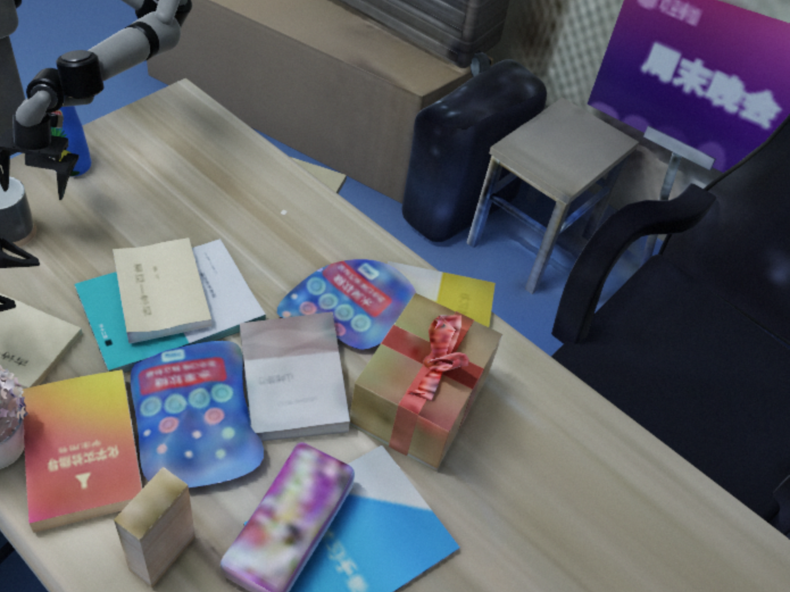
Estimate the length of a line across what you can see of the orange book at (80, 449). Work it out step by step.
True size ≈ 15.5 cm
Endpoints: (25, 459), (135, 441)
Size in the image = √((135 − 25)² + (459 − 441)²) = 111 px
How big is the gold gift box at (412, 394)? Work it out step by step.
True size ≈ 23.8 cm
Endpoints: (386, 445), (457, 311)
Size in the image = √((457 − 386)² + (445 − 311)²) = 152 px
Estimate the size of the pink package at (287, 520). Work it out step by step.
True size ≈ 21.6 cm
Endpoints: (246, 589), (329, 454)
Size in the image = √((329 − 246)² + (589 − 454)²) = 158 px
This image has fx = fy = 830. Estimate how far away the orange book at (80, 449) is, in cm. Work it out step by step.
Depth = focal length × true size ÷ size in the image = 830 × 15.5 ÷ 111 = 115.9 cm
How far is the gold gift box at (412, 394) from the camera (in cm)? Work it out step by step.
Depth = focal length × true size ÷ size in the image = 830 × 23.8 ÷ 152 = 130.0 cm
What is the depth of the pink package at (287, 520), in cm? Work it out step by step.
Depth = focal length × true size ÷ size in the image = 830 × 21.6 ÷ 158 = 113.5 cm
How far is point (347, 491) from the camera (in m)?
1.190
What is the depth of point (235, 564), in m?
1.105
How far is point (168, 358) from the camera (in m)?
1.336
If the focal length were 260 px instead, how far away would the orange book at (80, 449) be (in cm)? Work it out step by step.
Depth = focal length × true size ÷ size in the image = 260 × 15.5 ÷ 111 = 36.3 cm
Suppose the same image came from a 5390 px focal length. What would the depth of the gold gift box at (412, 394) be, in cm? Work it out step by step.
Depth = focal length × true size ÷ size in the image = 5390 × 23.8 ÷ 152 = 844.0 cm
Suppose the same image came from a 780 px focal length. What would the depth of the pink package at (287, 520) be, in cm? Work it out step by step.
Depth = focal length × true size ÷ size in the image = 780 × 21.6 ÷ 158 = 106.6 cm
